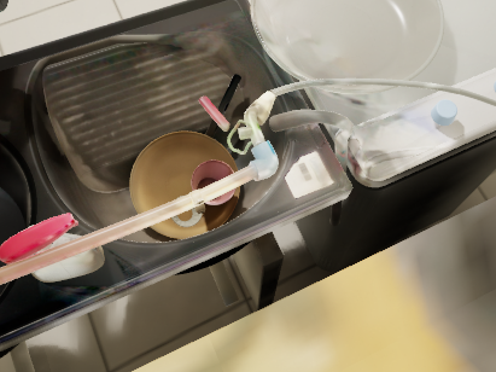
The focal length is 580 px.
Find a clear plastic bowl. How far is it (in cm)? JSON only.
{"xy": [379, 17], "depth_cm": 134.4}
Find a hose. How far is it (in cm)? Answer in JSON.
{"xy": [369, 81], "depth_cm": 107.2}
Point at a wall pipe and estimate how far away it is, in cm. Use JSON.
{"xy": [167, 213], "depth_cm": 80.0}
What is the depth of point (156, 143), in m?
1.288
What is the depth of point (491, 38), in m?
1.345
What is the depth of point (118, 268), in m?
1.027
